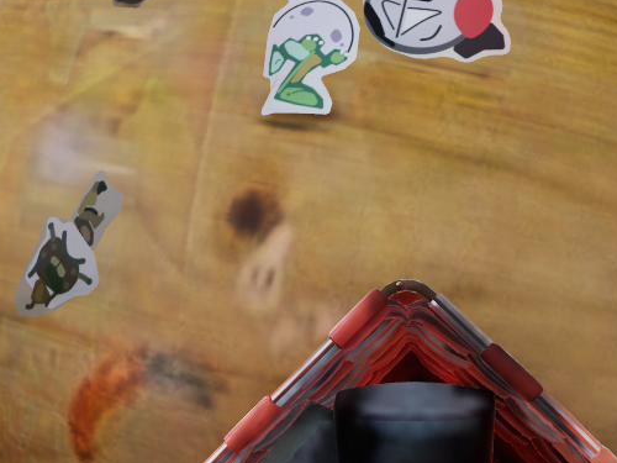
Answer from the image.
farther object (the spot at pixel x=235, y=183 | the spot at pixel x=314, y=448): the spot at pixel x=235, y=183
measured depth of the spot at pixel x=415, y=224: 8.3 inches
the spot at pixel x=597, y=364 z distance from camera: 7.3 inches
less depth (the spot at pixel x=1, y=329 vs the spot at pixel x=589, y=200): the spot at pixel x=589, y=200
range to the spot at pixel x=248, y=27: 9.7 inches
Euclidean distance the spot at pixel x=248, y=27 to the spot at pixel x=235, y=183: 2.7 inches
